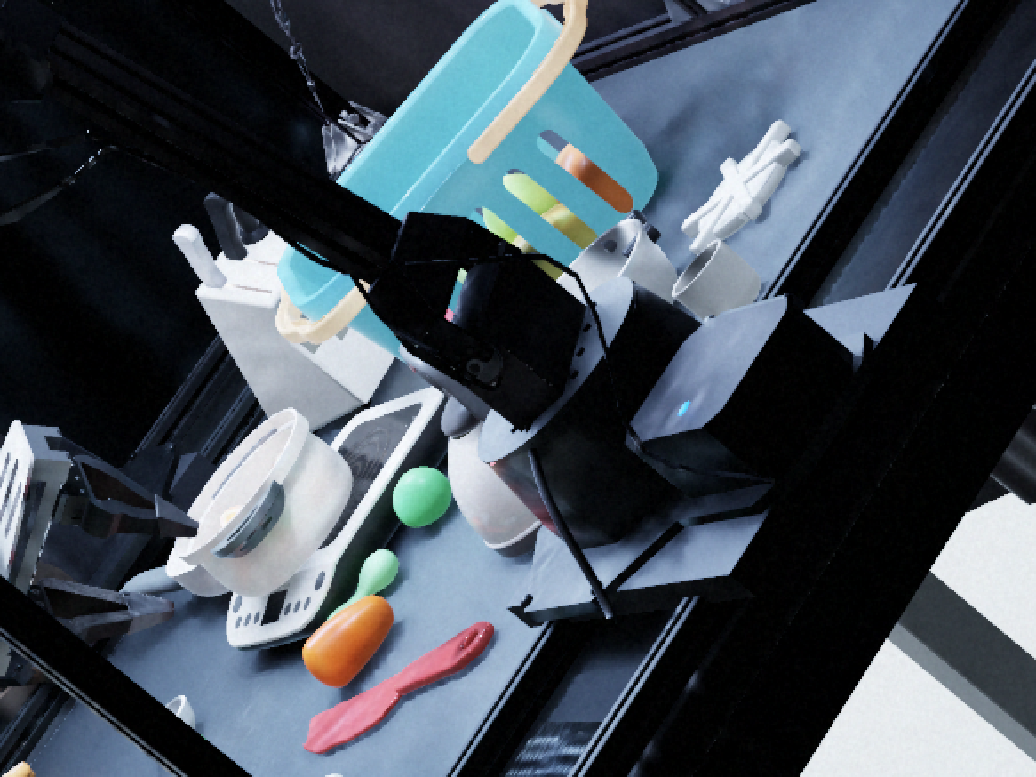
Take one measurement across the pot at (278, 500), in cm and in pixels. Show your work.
Real size: about 10.6 cm
Opposite edges: (212, 575), (323, 442)
Apparent size = sqrt((323 - 212)^2 + (575 - 442)^2) = 173 px
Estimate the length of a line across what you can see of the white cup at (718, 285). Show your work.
Real size: about 4.1 cm
Opposite edges: (694, 313), (742, 259)
Apparent size = sqrt((742 - 694)^2 + (313 - 259)^2) = 72 px
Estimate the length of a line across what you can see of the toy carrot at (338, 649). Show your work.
Real size: about 6.1 cm
Opposite edges: (313, 675), (387, 601)
Apparent size = sqrt((387 - 313)^2 + (675 - 601)^2) = 105 px
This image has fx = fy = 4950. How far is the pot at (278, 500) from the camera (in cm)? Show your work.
Depth = focal length * real size / apparent size = 4950 * 10.6 / 173 = 303.3 cm
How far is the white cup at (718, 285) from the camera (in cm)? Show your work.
Depth = focal length * real size / apparent size = 4950 * 4.1 / 72 = 281.9 cm
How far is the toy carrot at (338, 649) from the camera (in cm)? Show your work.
Depth = focal length * real size / apparent size = 4950 * 6.1 / 105 = 287.6 cm
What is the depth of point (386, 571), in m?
2.957
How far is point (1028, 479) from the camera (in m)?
3.632
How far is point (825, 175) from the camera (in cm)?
283.0
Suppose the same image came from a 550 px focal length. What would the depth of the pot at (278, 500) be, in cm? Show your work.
Depth = focal length * real size / apparent size = 550 * 10.6 / 173 = 33.7 cm
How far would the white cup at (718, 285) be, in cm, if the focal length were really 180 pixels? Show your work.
Depth = focal length * real size / apparent size = 180 * 4.1 / 72 = 10.2 cm
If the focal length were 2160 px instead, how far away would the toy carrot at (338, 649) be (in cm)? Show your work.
Depth = focal length * real size / apparent size = 2160 * 6.1 / 105 = 125.5 cm
